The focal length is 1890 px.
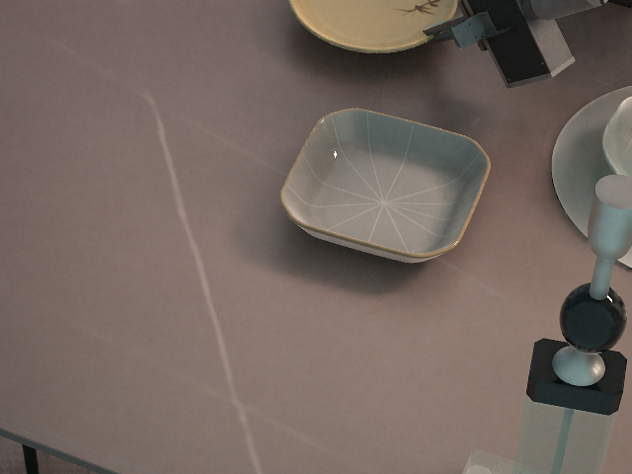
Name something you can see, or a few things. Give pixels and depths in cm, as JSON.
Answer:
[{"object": "clear stand", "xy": [593, 386], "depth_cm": 155.6}, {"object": "grey rectangular dish", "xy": [392, 174], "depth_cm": 207.9}]

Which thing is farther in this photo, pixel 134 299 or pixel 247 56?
pixel 247 56

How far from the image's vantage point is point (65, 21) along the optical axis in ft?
7.40

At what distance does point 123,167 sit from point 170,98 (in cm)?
12.6

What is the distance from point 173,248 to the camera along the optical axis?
6.549ft

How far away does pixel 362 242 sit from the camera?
6.405 ft

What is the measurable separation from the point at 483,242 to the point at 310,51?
360mm

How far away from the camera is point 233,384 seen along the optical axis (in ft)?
6.13

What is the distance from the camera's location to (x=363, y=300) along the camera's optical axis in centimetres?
195.4

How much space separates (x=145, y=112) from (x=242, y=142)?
12.0cm

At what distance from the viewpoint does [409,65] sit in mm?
2223

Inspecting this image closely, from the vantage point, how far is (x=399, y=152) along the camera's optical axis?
2095mm

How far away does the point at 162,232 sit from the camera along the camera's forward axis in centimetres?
201.2

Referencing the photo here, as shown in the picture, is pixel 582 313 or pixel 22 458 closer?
pixel 582 313

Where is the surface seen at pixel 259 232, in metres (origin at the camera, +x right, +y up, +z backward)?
(-0.061, 0.005, -2.018)

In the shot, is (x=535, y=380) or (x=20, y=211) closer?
(x=535, y=380)

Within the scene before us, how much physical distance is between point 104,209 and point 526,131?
490 mm

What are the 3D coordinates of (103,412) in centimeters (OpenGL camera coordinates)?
(-20.7, -17.0, -183.6)
